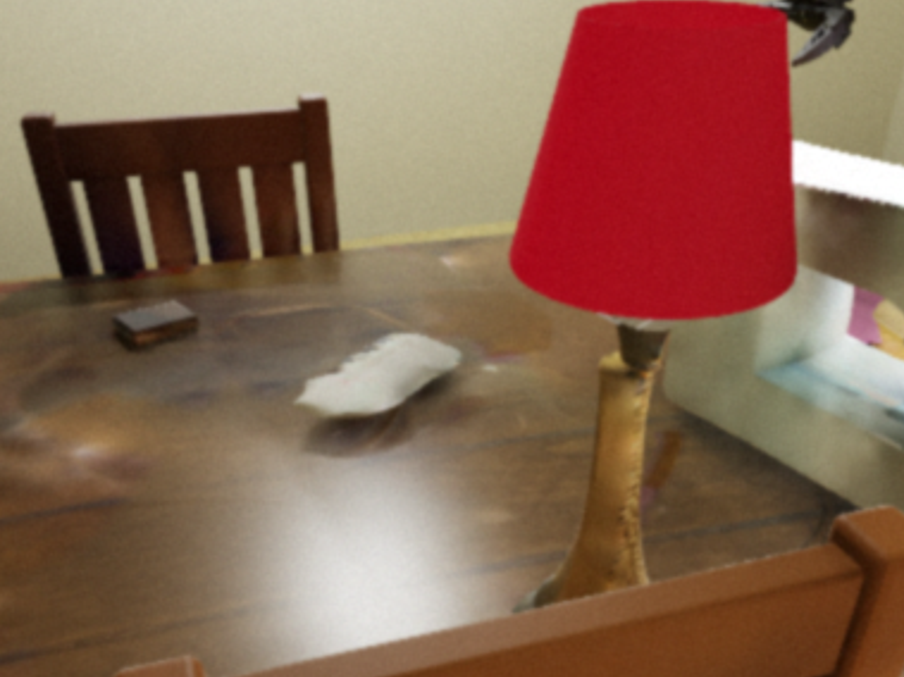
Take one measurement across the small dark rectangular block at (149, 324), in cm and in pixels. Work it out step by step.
Real size ≈ 9.4 cm
Edge pixels: (121, 331), (192, 314)
Size in pixels = sqrt((192 - 121)^2 + (331 - 314)^2) = 73 px
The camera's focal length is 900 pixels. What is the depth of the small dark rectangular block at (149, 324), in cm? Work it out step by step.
Distance from the camera = focal length * real size / size in pixels = 900 * 9.4 / 73 = 115.9 cm
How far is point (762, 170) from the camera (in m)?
0.472
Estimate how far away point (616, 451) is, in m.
0.613
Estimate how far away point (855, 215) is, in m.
0.782
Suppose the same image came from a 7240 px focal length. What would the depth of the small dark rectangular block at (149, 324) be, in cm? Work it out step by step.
Distance from the camera = focal length * real size / size in pixels = 7240 * 9.4 / 73 = 932.3 cm
